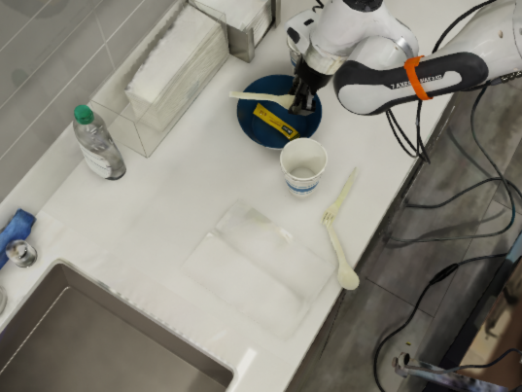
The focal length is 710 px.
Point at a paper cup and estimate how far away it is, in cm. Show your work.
Location: (298, 164)
Edge pixels: (279, 160), (327, 160)
Apparent size = 327 - 279 = 48 px
True size ≈ 9.0 cm
Depth = focal length × true size / apparent size = 710 × 9.0 / 48 = 133.1 cm
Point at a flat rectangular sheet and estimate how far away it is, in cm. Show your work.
Location: (240, 262)
Edge pixels: (208, 233), (310, 305)
Apparent size = √((310 - 208)² + (305 - 233)²) = 125 px
True size ≈ 24.3 cm
Depth = focal length × true size / apparent size = 710 × 24.3 / 125 = 138.0 cm
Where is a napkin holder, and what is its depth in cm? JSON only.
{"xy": [172, 108], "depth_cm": 146.4}
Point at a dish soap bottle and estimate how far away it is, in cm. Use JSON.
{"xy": [104, 151], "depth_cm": 132.6}
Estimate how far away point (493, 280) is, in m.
2.107
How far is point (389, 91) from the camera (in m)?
1.095
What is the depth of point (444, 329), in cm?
217.5
